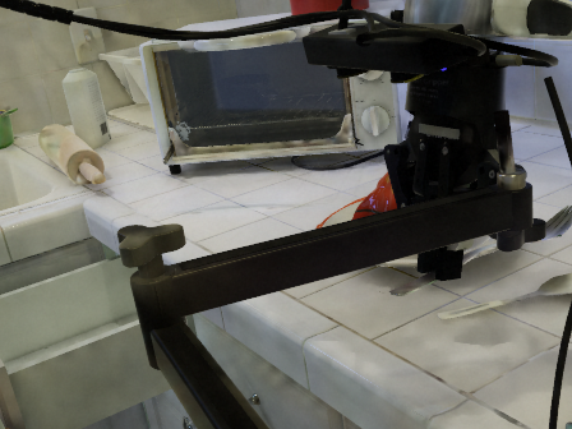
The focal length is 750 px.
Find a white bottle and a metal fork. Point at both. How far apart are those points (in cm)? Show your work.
White bottle: pixel (84, 106), depth ≈ 138.6 cm
Metal fork: pixel (553, 230), depth ≈ 65.4 cm
Offset in the image plane ≈ 67.0 cm
Depth offset = 138.6 - 65.4 = 73.2 cm
Straight-line distance = sqrt(offset in the image plane^2 + depth offset^2) = sqrt(67.0^2 + 73.2^2) = 99.2 cm
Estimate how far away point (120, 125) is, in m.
1.596
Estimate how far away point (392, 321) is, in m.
0.647
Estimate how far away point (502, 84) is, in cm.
54.4
